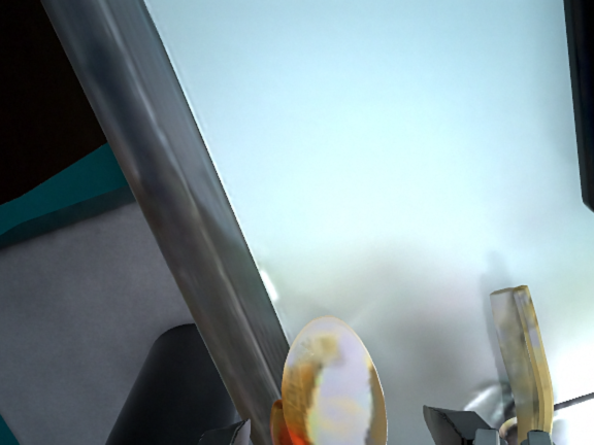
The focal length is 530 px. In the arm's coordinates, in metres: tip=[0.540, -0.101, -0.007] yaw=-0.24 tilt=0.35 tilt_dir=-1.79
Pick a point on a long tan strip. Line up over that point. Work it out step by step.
Long tan strip: at (532, 376)
Going straight down, the gripper lands at: (335, 406)
Error right in the image: about 0.093 m
Error up in the image: about -0.002 m
Image right, in the arm's axes = (cos(yaw), sin(yaw)) = (cos(-0.24), sin(-0.24)) = (0.971, -0.238)
Image up, in the arm's axes = (-sin(yaw), cos(yaw)) = (0.238, 0.971)
Move = error right * image right + error up * image up = 0.093 * (0.971, -0.238) + (-0.002) * (0.238, 0.971) = (0.090, -0.024) m
Goal = tip + move = (0.540, -0.101) + (0.090, -0.024) = (0.630, -0.125) m
Length of the move = sqrt(0.090^2 + (-0.024)^2) = 0.093 m
Lined up to begin with (within 0.02 m)? 0.093 >= 0.02, so no
